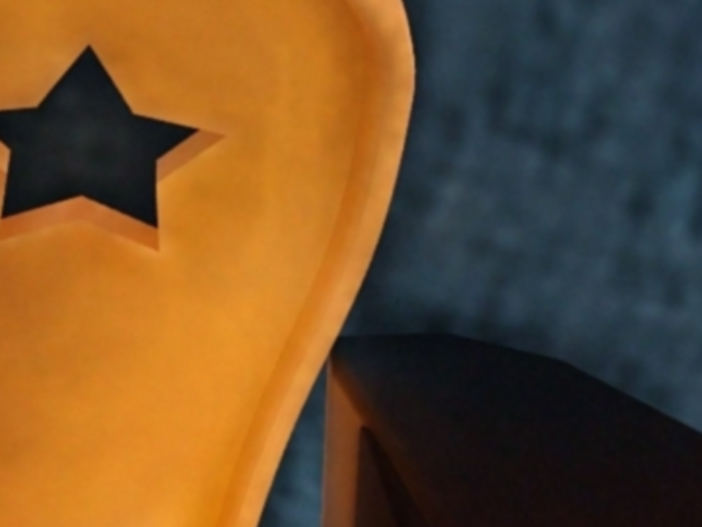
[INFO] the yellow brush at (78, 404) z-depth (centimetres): 6.7
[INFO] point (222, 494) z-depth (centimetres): 6.9
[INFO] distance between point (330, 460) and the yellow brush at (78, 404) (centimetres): 1.4
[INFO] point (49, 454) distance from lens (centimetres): 6.8
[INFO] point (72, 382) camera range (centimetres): 6.6
